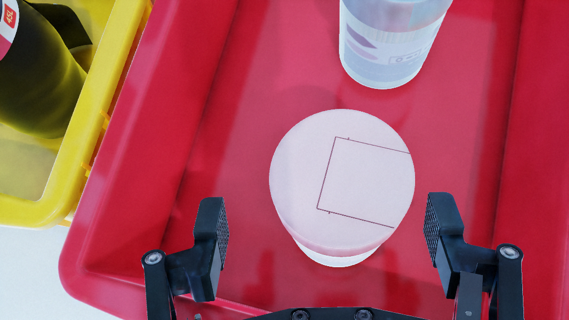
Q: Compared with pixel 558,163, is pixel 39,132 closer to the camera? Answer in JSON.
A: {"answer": false}
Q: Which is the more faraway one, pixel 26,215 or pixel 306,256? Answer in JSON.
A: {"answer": "pixel 306,256"}
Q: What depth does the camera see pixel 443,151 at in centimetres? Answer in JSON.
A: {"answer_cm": 24.9}
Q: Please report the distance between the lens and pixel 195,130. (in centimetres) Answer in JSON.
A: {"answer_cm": 26.2}
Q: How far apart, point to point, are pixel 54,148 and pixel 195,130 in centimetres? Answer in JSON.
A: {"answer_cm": 7.9}
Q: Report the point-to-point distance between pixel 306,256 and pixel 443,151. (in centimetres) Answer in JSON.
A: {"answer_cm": 8.7}
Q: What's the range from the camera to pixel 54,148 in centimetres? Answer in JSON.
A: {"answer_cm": 26.9}
